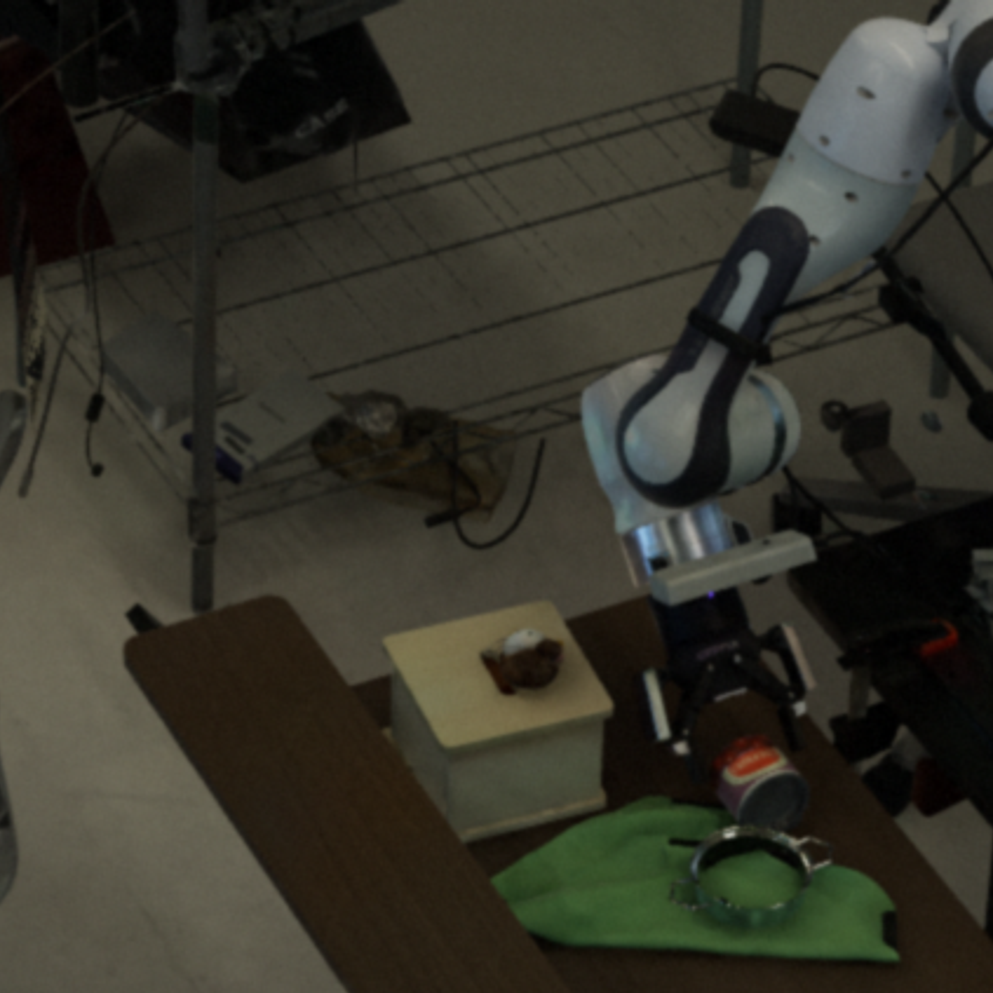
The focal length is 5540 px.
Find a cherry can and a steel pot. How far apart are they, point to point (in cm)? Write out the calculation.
Cherry can: at (747, 771), depth ≈ 453.4 cm
Steel pot: at (724, 841), depth ≈ 451.8 cm
Difference in the image plane ≈ 6.1 cm
Depth difference = 453.4 - 451.8 = 1.6 cm
Total distance = sqrt(difference in the image plane^2 + depth difference^2) = sqrt(6.1^2 + 1.6^2) = 6.3 cm
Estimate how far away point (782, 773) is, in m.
4.525
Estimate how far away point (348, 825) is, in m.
4.372
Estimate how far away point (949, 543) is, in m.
4.791
